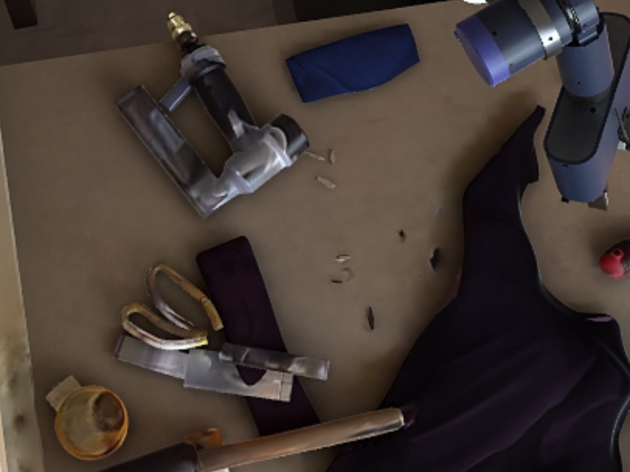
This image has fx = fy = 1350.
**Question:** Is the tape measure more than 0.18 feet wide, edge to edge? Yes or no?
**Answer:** yes

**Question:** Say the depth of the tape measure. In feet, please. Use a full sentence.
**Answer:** The estimated depth of the tape measure from the camera is 4.4 feet.

